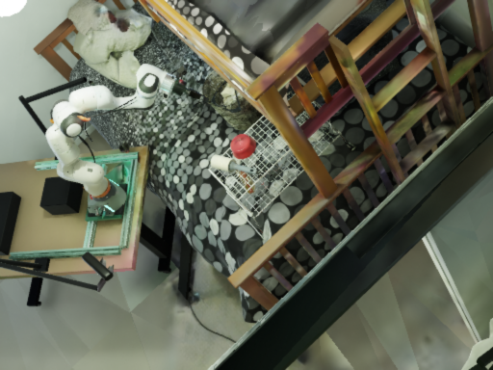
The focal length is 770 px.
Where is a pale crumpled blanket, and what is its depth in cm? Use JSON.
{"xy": [94, 24], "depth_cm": 441.3}
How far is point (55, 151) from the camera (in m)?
3.550
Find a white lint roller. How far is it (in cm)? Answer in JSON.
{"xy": [232, 166], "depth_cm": 341.2}
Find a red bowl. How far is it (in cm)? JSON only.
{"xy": [248, 145], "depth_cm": 342.5}
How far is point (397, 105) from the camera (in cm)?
372.3
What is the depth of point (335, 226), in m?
3.745
